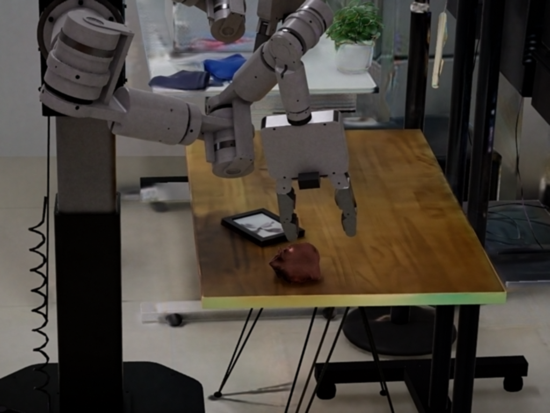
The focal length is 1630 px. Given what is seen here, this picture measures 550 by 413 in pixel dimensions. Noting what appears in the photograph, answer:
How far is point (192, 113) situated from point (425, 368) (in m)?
1.474

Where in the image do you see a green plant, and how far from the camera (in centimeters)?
(360, 41), 458.4 centimeters

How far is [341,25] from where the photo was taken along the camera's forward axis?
457.8 centimetres

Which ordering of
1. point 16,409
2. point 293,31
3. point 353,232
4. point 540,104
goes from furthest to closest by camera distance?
point 16,409 > point 540,104 > point 353,232 > point 293,31

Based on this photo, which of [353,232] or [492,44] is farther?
[492,44]

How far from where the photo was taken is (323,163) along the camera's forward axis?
10.174 feet

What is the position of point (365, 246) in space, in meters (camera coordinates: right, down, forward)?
(0.194, 0.086, 3.481)

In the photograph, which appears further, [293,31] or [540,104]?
[540,104]

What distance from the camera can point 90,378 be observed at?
3626 mm

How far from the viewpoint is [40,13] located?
3.237m

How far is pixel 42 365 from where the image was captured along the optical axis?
3957mm

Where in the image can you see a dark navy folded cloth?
[195, 79]

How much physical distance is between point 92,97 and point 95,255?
0.608 metres

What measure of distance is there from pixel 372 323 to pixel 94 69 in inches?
77.08

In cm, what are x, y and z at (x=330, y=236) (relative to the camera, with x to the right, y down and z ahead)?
(12.0, 6.5, 353.1)

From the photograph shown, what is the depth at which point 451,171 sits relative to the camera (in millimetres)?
3899

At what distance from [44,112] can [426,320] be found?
178.7 cm

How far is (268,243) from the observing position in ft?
11.387

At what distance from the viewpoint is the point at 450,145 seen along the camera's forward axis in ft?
12.732
